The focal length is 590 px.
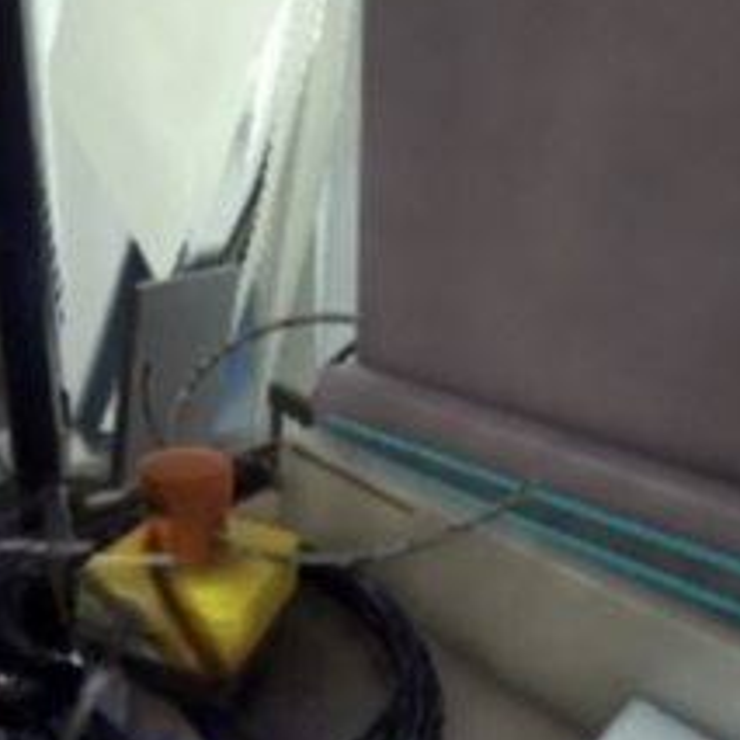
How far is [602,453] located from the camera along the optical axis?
260 millimetres

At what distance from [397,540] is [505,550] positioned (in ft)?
0.207

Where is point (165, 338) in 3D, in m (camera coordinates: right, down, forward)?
(-0.304, -0.028, 0.865)

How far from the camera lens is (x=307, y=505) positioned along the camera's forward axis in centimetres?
34.7

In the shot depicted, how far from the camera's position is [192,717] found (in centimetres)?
21.8

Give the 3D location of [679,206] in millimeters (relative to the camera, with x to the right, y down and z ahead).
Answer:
(113, -54, 240)

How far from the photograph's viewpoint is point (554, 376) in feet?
0.936

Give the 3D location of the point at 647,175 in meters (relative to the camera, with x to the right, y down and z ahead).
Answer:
(0.103, -0.067, 0.246)

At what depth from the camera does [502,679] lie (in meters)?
0.263

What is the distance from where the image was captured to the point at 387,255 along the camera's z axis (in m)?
0.341

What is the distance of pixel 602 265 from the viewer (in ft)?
0.861

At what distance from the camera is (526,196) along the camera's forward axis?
0.280 m

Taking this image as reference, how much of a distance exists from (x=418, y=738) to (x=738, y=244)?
21.2 centimetres

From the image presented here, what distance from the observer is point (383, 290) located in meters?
0.347
